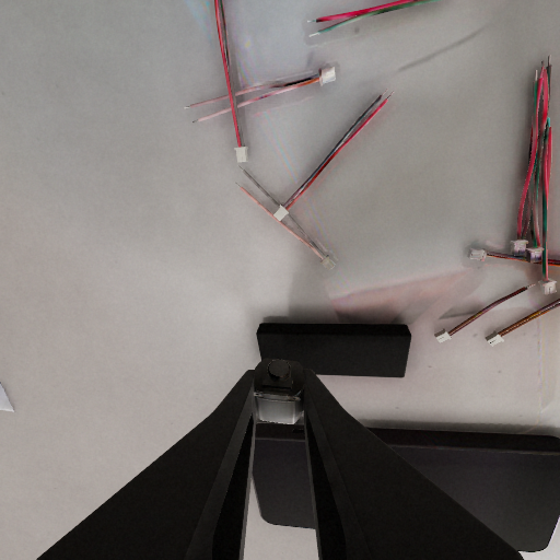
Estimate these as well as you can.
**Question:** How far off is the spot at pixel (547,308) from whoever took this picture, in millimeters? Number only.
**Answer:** 117

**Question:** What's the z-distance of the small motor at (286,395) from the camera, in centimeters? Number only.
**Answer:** 9.8

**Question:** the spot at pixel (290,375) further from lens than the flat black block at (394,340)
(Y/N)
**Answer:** N

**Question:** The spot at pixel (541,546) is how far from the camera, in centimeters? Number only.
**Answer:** 15.8

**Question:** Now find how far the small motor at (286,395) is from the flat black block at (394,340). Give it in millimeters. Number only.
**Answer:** 56

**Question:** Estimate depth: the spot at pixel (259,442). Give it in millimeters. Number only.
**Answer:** 160

